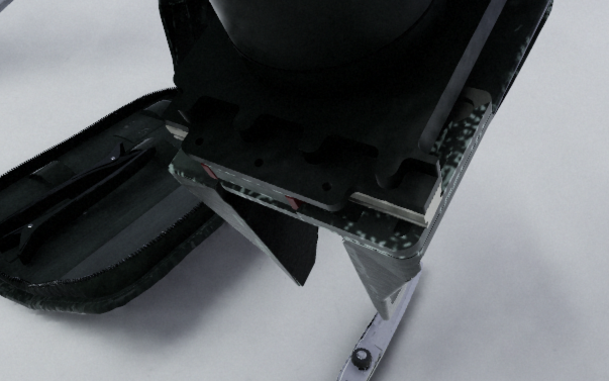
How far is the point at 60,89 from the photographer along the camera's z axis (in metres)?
0.51

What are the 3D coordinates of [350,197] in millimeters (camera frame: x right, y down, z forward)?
(11, 2, 143)

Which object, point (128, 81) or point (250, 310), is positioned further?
point (128, 81)

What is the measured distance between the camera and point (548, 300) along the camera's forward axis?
293 mm

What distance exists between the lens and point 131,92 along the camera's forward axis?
49.8cm

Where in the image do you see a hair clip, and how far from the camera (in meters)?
[46, 223], 0.336 meters

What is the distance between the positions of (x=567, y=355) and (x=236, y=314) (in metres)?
0.16

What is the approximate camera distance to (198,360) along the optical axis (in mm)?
273

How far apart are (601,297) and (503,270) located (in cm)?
4.7

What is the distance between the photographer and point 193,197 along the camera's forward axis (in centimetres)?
33.4

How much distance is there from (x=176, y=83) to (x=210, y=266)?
0.18 metres

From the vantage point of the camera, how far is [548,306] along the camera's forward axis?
290mm

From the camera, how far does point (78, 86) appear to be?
51.3cm

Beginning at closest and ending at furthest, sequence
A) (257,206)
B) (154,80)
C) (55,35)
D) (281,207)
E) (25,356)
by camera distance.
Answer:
(281,207)
(257,206)
(25,356)
(154,80)
(55,35)

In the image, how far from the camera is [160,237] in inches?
10.41

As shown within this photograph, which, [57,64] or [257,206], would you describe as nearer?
[257,206]

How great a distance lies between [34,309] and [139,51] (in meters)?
0.34

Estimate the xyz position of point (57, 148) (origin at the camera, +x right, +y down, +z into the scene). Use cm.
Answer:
(-17.7, -3.0, 41.0)
